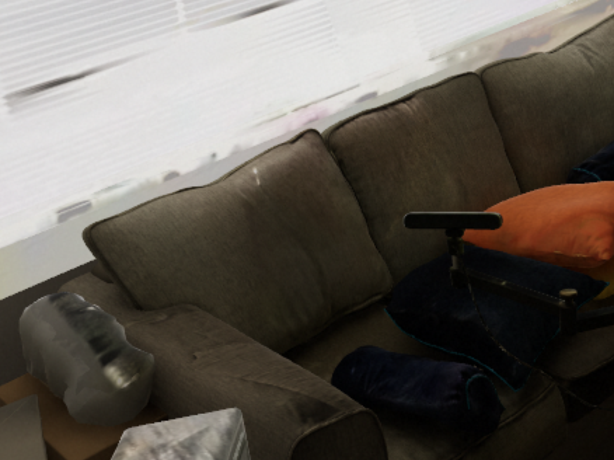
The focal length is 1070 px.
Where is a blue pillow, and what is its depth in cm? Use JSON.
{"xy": [397, 377], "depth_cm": 234.3}
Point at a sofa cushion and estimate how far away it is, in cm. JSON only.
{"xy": [275, 248], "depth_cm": 258.5}
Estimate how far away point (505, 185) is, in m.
3.070
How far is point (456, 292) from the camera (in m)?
2.524
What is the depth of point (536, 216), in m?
2.789
